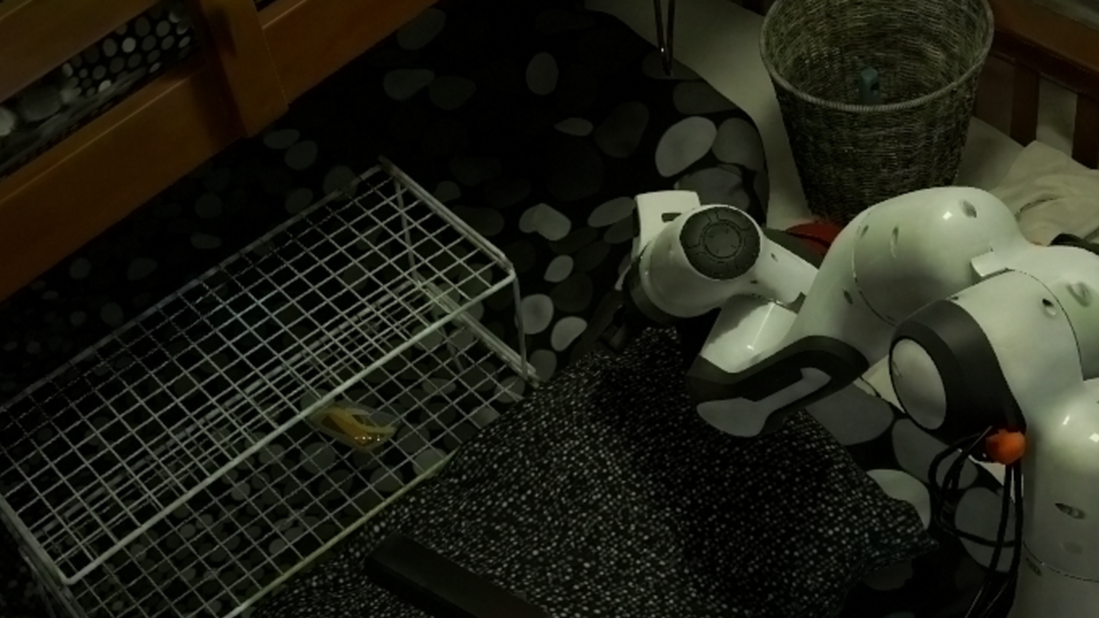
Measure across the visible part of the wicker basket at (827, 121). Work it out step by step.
True span ~ 25.6 cm
Opposite edges: (781, 114), (988, 49)
Span in pixels = sqrt((988 - 781)**2 + (114 - 49)**2) = 217 px
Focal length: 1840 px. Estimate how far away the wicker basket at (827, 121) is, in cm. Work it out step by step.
Depth = focal length * true span / span in pixels = 1840 * 25.6 / 217 = 217.1 cm
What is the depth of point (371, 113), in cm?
259.7
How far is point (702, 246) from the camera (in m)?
1.632
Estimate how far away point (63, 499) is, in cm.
221.2
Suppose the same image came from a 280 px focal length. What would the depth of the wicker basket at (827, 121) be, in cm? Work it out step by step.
Depth = focal length * true span / span in pixels = 280 * 25.6 / 217 = 33.0 cm
